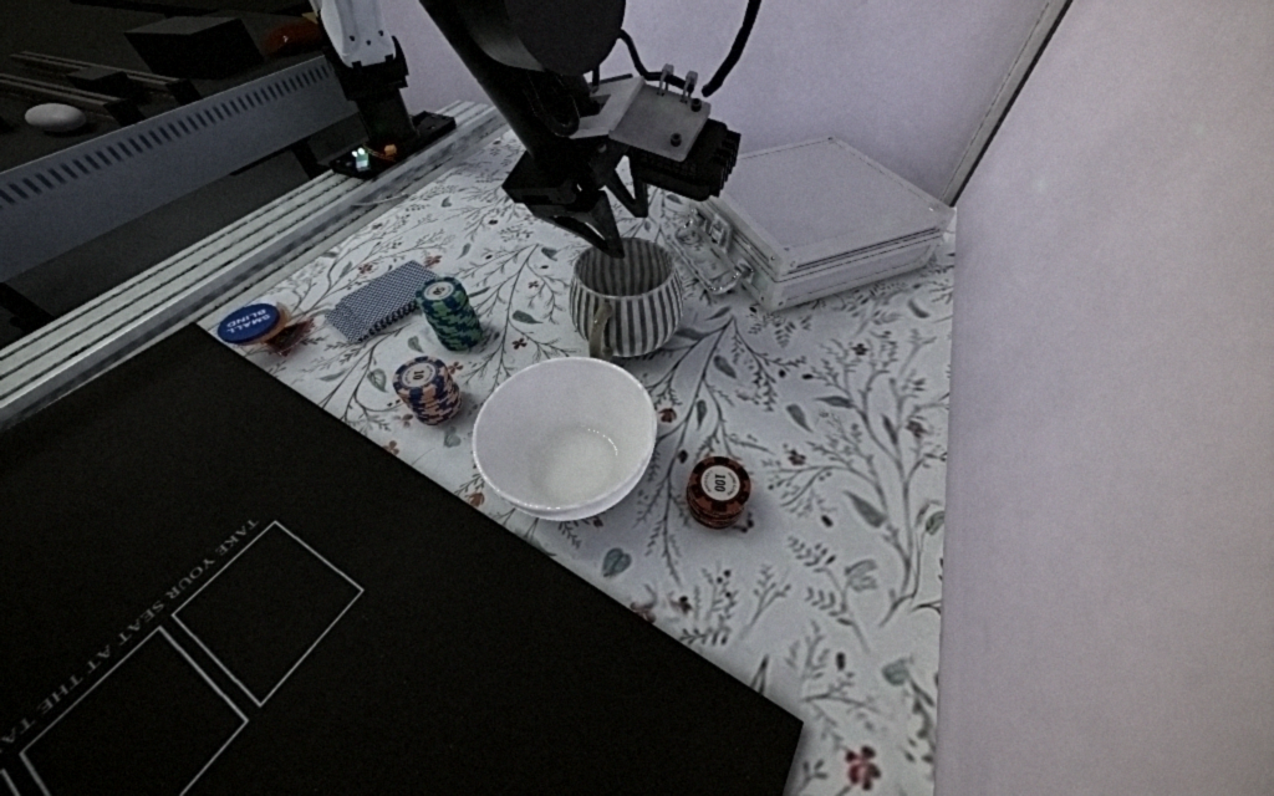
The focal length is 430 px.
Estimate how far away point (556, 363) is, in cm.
32.2
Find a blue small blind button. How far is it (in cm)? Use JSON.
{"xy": [245, 331], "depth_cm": 38.8}
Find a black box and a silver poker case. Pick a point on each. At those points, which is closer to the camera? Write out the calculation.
Black box: at (209, 44), depth ≈ 80.8 cm
Silver poker case: at (786, 236), depth ≈ 40.4 cm
Compare the depths: 40.4 < 80.8
Closer to the camera: silver poker case
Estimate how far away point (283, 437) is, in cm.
35.2
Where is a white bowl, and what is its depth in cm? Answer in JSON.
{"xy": [586, 459], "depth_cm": 33.1}
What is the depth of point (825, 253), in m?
0.396
